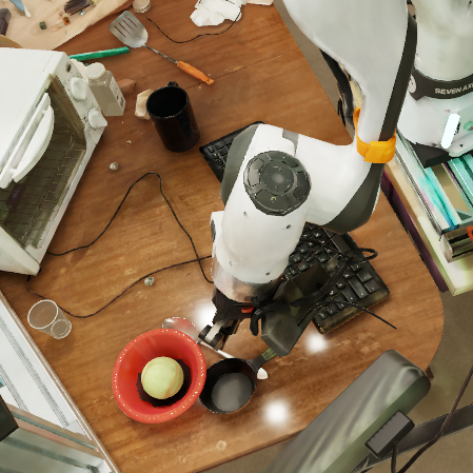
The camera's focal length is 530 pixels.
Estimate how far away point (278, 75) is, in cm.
111.7
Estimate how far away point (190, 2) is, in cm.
125.4
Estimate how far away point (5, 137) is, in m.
0.845
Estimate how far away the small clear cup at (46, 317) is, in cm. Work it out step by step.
Actual span ≈ 7.4 cm
Edge pixels: (33, 305), (65, 336)
Span in the image = √((65 − 33)² + (336 − 305)²) = 45 px
Distance = focal length × actual span / span in the image = 530 × 7.4 / 45 = 87.2 cm
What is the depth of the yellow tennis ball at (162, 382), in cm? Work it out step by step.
Actual span ≈ 6.3 cm
Edge pixels: (162, 357), (162, 399)
Span in the image = 399 − 357 = 42 px
Distance = focal length × actual span / span in the image = 530 × 6.3 / 42 = 79.5 cm
